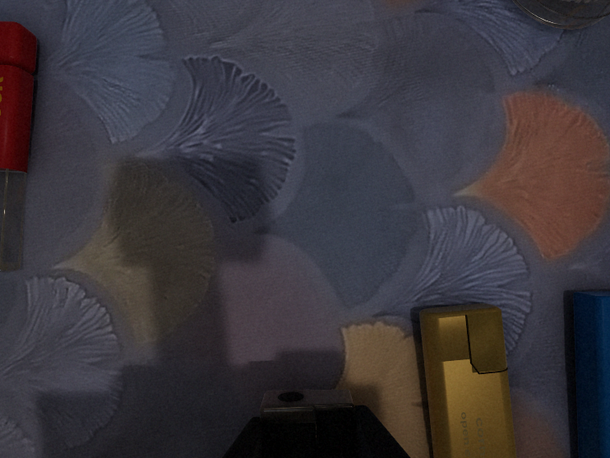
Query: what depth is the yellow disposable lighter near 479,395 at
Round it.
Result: The camera is 0.12 metres from the yellow disposable lighter near 479,395.
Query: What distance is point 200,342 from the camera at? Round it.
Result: Roughly 0.13 metres.
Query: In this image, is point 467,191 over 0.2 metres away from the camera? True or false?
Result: False
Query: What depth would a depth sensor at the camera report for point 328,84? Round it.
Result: Somewhere near 0.13 metres.
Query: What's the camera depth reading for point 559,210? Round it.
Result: Point 559,210 sits about 0.13 metres away.
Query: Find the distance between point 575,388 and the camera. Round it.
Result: 0.13 metres.
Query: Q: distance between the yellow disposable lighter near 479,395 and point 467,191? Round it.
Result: 0.06 metres
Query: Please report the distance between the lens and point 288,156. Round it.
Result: About 0.13 metres.
